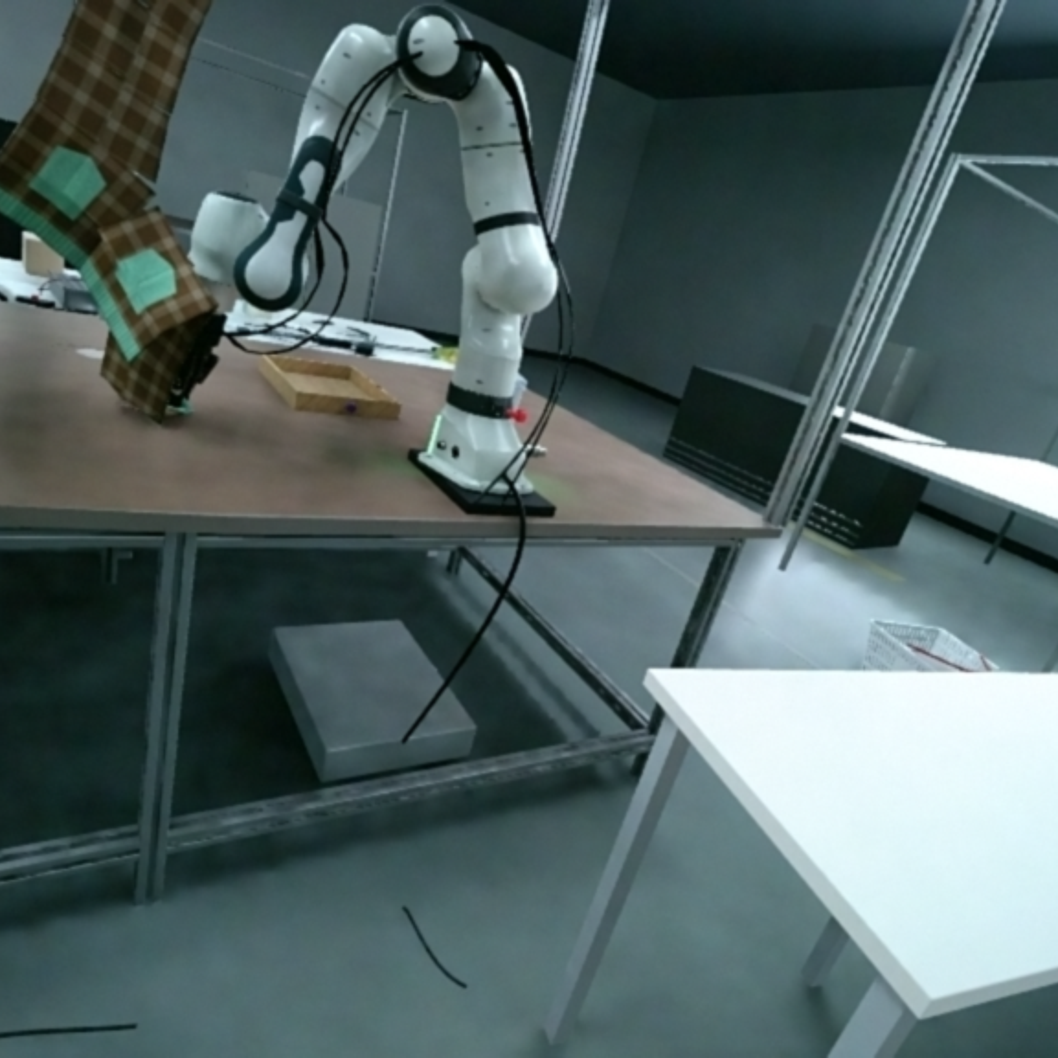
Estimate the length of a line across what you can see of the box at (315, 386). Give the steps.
Physical size ≈ 28.8 cm
Endpoints: (268, 380), (396, 398)
Size in pixels = √((396 - 268)² + (398 - 380)²) = 129 px
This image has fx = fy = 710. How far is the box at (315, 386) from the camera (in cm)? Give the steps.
Distance = focal length × physical size / size in pixels = 710 × 28.8 / 129 = 158.5 cm
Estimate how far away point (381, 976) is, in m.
1.160
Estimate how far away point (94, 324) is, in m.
1.716
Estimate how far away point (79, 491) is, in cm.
88.0
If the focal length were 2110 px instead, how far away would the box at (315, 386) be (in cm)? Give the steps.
Distance = focal length × physical size / size in pixels = 2110 × 28.8 / 129 = 471.1 cm
